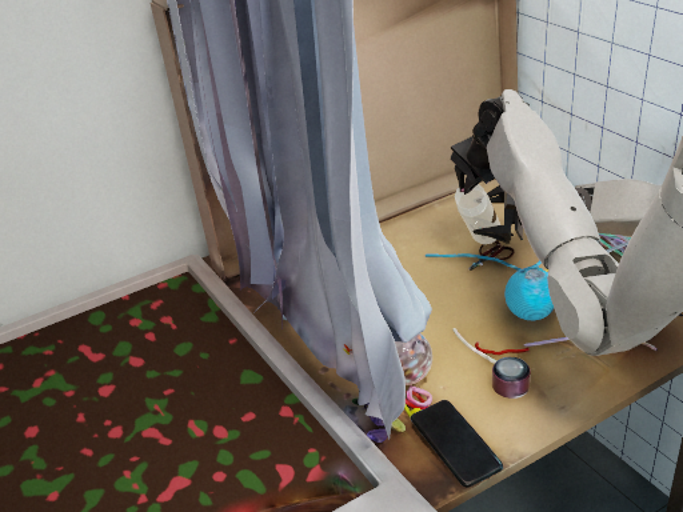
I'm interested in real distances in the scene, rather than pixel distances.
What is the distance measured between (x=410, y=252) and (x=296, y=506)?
74.7 centimetres

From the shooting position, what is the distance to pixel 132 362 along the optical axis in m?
1.61

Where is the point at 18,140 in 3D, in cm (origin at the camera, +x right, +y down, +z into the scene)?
(-62.3, -22.2, 158.5)

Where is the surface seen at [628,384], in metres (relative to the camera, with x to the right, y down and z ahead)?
(0.516, 0.231, 1.477)

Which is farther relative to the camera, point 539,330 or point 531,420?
point 539,330

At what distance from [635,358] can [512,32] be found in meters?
0.92

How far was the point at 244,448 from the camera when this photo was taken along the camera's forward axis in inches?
55.15

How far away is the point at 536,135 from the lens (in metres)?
1.39

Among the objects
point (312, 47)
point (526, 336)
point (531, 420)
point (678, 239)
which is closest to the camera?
point (678, 239)

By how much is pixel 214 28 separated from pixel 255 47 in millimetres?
156

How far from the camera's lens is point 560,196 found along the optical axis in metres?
1.31

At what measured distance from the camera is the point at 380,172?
2037 millimetres

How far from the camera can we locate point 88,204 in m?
1.72

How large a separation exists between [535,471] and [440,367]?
2.926ft

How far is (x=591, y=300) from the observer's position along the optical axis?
47.08 inches

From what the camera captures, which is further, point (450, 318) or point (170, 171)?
point (170, 171)

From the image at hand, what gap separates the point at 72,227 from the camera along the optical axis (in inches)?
67.98

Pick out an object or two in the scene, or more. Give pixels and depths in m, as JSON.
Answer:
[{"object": "black phone", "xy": [466, 459], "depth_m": 1.348}, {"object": "grey curtain", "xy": [323, 275], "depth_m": 1.430}]
